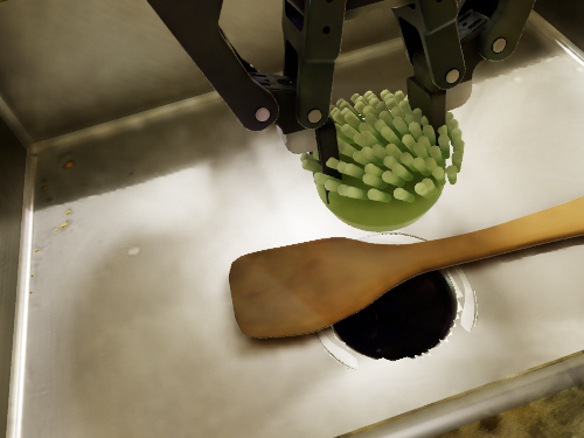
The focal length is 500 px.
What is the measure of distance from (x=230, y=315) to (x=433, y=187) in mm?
208

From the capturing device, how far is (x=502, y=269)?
1.134ft

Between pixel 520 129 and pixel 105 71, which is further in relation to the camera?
pixel 105 71

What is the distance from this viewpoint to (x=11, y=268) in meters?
0.383

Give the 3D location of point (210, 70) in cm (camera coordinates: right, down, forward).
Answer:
(-2.5, -4.6, 15.9)

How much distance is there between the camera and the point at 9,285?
0.372 m

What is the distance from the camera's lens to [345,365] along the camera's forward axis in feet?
1.048

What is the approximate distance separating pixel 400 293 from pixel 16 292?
289 millimetres

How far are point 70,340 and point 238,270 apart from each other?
5.06 inches

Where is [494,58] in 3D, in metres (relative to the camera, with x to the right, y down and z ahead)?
(0.073, -0.058, 0.182)

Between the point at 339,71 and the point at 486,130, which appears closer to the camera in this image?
the point at 486,130

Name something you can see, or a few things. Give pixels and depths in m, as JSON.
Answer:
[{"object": "green scrub brush", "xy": [410, 162], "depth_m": 0.187}]

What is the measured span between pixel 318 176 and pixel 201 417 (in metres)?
0.194

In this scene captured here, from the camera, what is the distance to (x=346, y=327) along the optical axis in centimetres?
35.2

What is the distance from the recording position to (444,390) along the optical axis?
0.974 ft

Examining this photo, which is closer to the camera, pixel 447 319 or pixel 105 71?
pixel 447 319

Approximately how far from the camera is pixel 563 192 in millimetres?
376

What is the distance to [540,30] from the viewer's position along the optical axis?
19.66 inches
